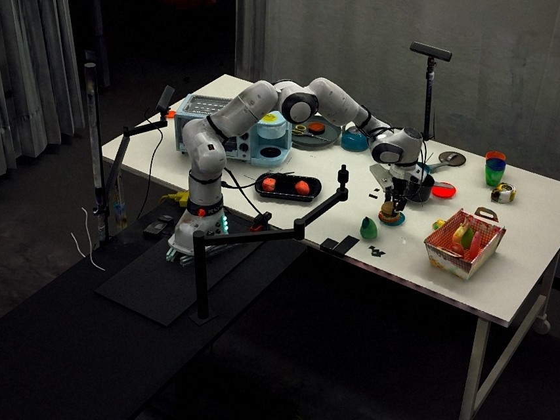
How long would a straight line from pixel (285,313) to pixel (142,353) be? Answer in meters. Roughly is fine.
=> 1.4 meters
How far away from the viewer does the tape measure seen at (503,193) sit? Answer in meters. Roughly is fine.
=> 3.3 meters
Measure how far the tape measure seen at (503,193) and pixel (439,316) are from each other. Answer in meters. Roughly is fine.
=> 0.8 meters
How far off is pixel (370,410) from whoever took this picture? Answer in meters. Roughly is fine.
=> 3.4 meters
